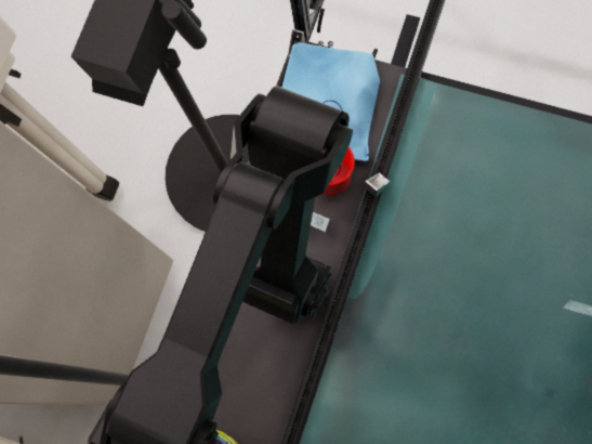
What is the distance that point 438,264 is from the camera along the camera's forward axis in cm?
93.5

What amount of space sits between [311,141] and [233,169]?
7.4 cm

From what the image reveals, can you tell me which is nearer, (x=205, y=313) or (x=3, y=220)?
(x=205, y=313)

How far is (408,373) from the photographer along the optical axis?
0.91 m

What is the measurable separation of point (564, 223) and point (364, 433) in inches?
14.38

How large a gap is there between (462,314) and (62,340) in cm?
69.6

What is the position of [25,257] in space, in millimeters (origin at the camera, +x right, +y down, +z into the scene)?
(-384, 50, 1046)

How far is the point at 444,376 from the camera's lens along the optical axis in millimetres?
901

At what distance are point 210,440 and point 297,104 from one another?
26.3 centimetres

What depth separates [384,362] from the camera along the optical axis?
911 mm

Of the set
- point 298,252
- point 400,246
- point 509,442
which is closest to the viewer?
point 298,252

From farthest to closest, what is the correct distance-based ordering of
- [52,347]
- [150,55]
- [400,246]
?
1. [52,347]
2. [150,55]
3. [400,246]

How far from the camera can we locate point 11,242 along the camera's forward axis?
99.6cm

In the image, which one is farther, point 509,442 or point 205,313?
point 509,442

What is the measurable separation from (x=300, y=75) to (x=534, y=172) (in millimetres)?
335

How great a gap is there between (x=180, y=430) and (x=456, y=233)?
526 mm

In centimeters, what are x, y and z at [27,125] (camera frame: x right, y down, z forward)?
(-48.5, -17.5, 132.4)

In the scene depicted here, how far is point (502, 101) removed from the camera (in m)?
0.98

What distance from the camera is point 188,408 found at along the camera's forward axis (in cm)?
52.5

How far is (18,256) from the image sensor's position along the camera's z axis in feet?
3.37

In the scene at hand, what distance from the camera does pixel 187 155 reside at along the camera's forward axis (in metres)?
1.77

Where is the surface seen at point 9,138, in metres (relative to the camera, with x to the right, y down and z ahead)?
(-0.358, -0.105, 0.917)

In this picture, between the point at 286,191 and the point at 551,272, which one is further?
the point at 551,272
